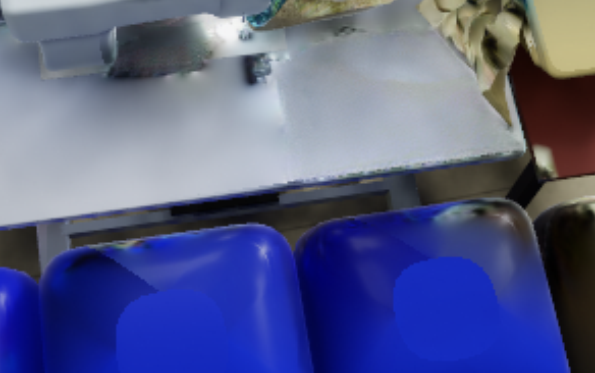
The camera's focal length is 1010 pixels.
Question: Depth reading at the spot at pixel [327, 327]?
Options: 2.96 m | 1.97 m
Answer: 1.97 m

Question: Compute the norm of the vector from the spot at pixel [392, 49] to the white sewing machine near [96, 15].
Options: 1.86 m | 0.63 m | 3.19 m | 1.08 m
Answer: 0.63 m

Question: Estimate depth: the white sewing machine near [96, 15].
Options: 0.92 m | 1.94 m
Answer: 1.94 m

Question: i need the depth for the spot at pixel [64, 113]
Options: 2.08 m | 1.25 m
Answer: 2.08 m

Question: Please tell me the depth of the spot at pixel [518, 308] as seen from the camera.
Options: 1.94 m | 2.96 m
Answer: 1.94 m

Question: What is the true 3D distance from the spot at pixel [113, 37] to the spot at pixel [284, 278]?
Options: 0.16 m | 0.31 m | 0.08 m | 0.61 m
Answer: 0.61 m

